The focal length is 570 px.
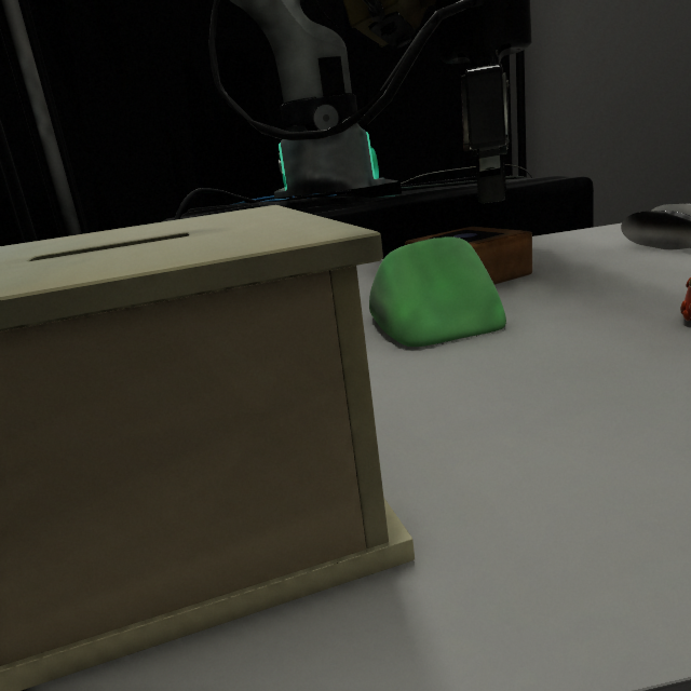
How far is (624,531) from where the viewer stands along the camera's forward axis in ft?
0.633

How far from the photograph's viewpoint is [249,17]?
2039 millimetres

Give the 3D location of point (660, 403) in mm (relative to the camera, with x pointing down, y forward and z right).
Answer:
(28, 273, 150)

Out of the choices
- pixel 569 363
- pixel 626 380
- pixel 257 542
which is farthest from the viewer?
pixel 569 363

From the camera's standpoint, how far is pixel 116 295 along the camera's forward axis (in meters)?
0.140

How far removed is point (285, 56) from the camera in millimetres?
841

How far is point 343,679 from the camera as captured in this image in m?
0.152

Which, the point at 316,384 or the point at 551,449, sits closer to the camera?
the point at 316,384

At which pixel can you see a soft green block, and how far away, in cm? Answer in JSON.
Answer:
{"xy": [433, 292], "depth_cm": 39.4}

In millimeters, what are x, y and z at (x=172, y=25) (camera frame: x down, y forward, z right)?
(-1142, 2040, -618)

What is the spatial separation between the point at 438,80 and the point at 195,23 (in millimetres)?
918

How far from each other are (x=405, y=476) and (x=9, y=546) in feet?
0.476

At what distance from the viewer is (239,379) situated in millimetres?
157

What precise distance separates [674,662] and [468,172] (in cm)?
235.6

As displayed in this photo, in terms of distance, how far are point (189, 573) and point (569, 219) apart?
2.443 ft

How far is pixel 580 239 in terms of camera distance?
66.7 cm

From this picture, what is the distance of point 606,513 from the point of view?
20.3 centimetres

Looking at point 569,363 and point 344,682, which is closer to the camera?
point 344,682
